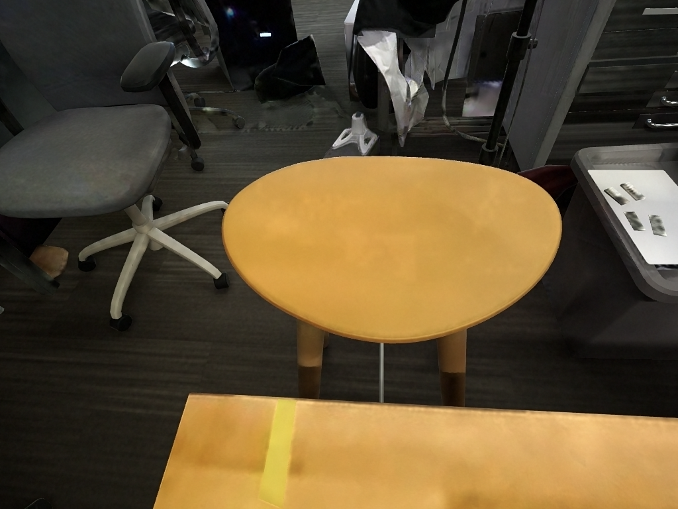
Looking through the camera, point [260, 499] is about 0.34 m away.
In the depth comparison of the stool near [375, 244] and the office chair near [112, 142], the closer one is the stool.
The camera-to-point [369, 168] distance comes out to 0.59 m.
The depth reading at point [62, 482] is 1.08 m.
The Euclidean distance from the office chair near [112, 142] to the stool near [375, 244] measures 1.01 m.
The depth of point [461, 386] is 0.59 m.
